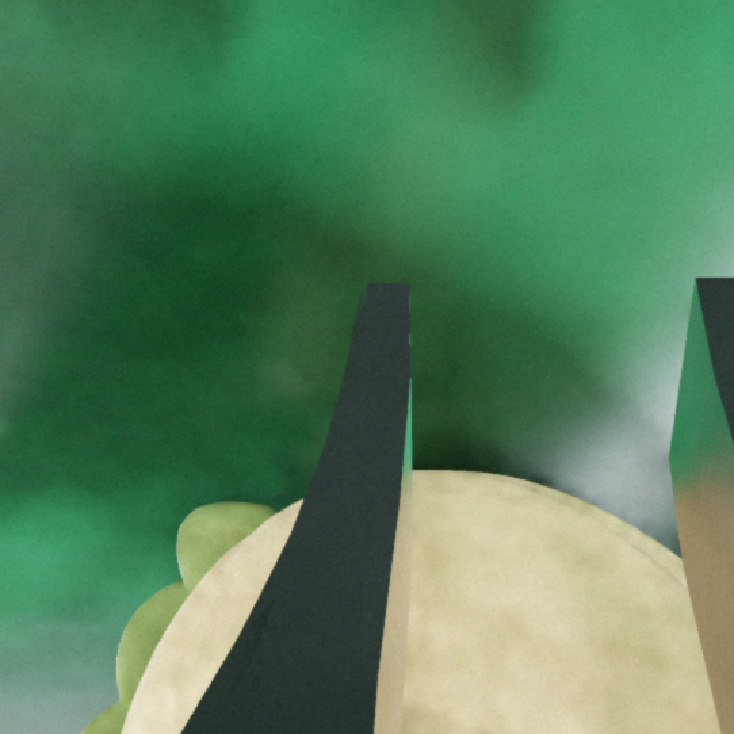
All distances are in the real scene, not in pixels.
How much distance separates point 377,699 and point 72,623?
14.8cm

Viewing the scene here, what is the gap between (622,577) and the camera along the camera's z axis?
0.139 m

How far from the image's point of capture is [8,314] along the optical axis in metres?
0.166

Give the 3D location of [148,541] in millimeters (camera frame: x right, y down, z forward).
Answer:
(-29, 23, 199)

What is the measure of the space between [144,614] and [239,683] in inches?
4.04

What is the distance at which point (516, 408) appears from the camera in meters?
0.161

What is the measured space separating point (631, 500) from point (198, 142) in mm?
68

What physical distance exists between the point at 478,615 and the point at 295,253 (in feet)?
0.139

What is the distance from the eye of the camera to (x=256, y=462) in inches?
7.05

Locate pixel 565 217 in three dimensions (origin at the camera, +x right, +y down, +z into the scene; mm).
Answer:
(19, -14, 137)

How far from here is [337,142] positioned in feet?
0.444

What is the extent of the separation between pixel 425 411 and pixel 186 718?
1.81 inches

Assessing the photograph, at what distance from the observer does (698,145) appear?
12.7 cm

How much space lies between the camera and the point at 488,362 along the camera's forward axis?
15.6 cm

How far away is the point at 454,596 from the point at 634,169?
4.2cm

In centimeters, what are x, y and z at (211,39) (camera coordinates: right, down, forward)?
(-1.4, -3.0, 12.9)

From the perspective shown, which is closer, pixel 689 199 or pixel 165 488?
pixel 689 199

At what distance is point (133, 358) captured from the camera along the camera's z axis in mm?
168

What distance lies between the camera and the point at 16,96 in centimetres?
13.9
